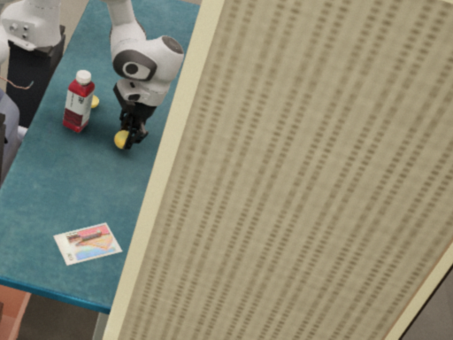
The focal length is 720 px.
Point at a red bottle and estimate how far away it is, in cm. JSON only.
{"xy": [79, 116], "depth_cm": 200.6}
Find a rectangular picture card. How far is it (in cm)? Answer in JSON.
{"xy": [86, 237], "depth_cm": 175.8}
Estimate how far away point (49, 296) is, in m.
1.633
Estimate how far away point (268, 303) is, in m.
1.404
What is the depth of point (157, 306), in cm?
150.4
